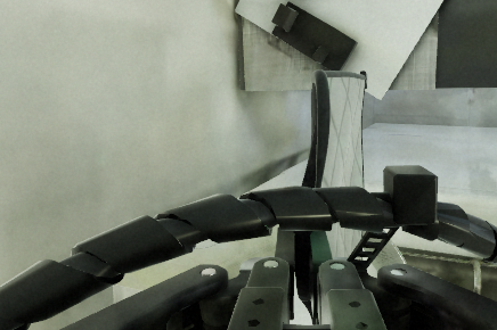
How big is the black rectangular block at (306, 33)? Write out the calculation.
Physical size ≈ 13.4 cm
Opposite edges: (274, 14), (348, 58)
Size in the image = √((348 - 274)² + (58 - 14)²) = 86 px
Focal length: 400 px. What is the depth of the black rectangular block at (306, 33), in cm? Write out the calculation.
Depth = focal length × physical size / size in the image = 400 × 13.4 / 86 = 62.3 cm
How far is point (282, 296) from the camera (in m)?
0.103
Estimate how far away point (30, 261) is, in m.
0.377
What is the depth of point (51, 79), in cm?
38.9
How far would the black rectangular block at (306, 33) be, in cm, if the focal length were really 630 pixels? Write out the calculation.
Depth = focal length × physical size / size in the image = 630 × 13.4 / 86 = 98.2 cm
